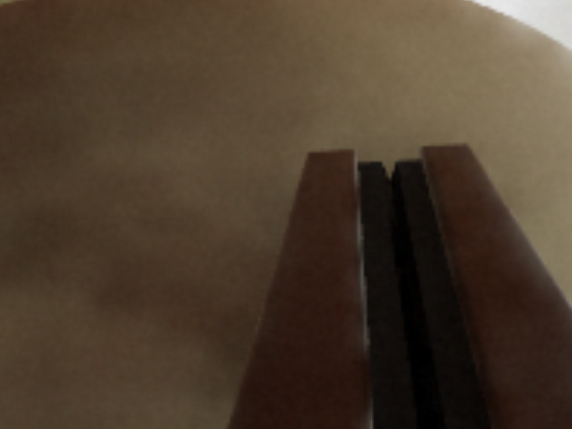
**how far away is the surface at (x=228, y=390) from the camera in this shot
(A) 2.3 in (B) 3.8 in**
(B)

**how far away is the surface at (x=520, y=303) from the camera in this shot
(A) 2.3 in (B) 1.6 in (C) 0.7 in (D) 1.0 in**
(A)

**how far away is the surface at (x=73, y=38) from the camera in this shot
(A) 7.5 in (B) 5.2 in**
(B)

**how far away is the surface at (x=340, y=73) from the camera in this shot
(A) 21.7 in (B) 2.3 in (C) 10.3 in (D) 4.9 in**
(D)

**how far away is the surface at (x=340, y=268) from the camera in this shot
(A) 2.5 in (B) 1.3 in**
(A)

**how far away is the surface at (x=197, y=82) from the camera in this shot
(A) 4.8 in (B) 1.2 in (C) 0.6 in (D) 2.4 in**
(A)

